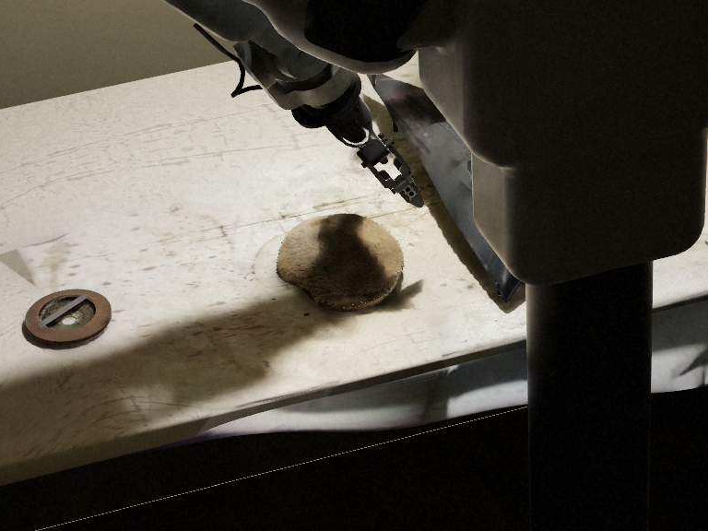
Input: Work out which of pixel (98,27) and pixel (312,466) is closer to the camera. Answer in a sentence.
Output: Pixel (98,27) and pixel (312,466) differ in depth, and the closer of them is pixel (98,27).
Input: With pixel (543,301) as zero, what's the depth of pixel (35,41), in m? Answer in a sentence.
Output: The depth gap between pixel (543,301) and the farther pixel (35,41) is 0.82 meters.
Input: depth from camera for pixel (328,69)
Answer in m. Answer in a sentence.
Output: Pixel (328,69) sits 2.52 meters from the camera.
